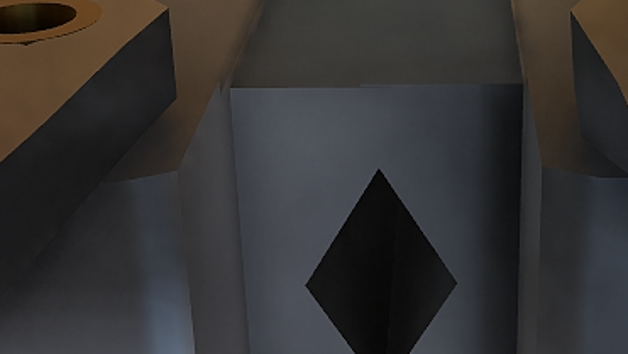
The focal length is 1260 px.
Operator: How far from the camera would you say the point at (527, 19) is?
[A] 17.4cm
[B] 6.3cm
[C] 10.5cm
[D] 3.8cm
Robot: B
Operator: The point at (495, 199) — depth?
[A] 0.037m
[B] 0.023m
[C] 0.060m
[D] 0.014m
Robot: C
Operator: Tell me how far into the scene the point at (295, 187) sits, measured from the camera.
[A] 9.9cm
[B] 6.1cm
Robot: B
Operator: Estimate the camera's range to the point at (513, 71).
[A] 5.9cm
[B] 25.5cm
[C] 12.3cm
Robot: A
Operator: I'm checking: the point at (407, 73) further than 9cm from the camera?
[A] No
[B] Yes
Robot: A
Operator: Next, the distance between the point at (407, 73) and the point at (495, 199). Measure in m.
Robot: 0.007m.
